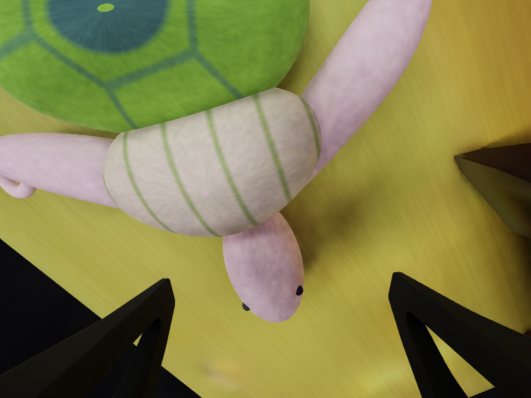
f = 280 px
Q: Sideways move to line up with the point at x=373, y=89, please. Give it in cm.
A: 5.0 centimetres to the right
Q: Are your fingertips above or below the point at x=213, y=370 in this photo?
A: Above
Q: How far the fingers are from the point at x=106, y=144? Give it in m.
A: 0.131 metres
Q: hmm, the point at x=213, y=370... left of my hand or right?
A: Left
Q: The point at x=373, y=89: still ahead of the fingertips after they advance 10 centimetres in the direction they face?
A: No
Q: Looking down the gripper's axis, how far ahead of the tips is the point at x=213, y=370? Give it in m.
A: 0.123 metres
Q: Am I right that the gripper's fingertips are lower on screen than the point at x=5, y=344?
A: No
